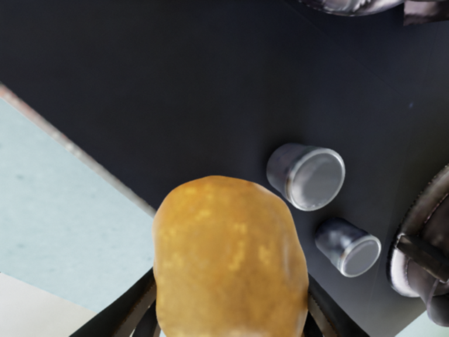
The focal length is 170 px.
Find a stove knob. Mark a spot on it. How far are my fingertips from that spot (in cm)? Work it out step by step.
Where the fingertips would meet: at (231, 267), depth ~ 9.2 cm
Stove knob: at (341, 242), depth ~ 13.7 cm
Forward = object depth - fingertip depth = 13.7 - 9.2 = 4.5 cm
Right of the fingertips ~ 8.8 cm
Down from the fingertips ~ 0.6 cm
Distance = sqrt(forward**2 + right**2 + down**2) = sqrt(4.5**2 + 8.8**2 + 0.6**2) = 9.9 cm
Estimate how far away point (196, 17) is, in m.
0.093
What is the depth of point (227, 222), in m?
0.052
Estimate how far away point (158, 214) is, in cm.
6.2
